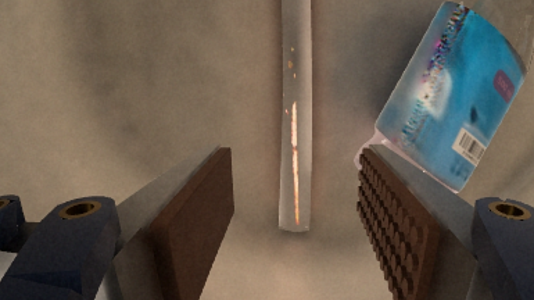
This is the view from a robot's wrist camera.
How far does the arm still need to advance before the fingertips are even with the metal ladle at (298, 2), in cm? 9.6 cm
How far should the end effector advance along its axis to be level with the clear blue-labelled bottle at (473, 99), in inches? 2.4 in
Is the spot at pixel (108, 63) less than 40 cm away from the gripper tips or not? Yes
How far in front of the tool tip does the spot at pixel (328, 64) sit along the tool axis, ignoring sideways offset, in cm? 11.8 cm
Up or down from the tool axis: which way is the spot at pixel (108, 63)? Up
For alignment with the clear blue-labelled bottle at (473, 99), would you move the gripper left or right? Right
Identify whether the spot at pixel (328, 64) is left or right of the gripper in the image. Right
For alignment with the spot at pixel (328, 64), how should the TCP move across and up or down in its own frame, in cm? 2.0 cm to the right and 3.6 cm up
